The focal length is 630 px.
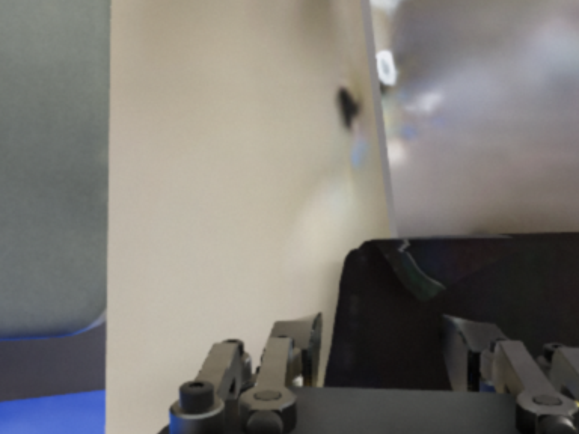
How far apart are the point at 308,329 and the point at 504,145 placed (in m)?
0.131

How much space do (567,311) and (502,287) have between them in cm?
2.7

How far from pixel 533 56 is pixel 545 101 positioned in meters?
0.021

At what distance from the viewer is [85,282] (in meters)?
0.706

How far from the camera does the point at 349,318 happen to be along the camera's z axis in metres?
0.238

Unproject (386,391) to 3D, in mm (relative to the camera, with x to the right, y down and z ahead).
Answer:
(21, 38, 137)

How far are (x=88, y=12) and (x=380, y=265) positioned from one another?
629mm

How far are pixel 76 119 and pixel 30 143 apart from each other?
0.183ft

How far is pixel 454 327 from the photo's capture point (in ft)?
0.618

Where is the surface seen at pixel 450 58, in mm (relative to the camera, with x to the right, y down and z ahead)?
(68, -67, 263)

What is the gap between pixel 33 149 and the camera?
2.343ft

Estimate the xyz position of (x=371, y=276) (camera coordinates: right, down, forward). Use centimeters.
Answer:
(3.2, 2.3, 24.1)

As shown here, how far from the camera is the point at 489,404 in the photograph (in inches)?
5.12

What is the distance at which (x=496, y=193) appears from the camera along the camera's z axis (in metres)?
0.261

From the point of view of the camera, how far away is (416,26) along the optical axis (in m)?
0.262

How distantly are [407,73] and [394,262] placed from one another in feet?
0.268

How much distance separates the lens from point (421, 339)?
0.759 feet

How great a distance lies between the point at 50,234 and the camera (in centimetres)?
70.6
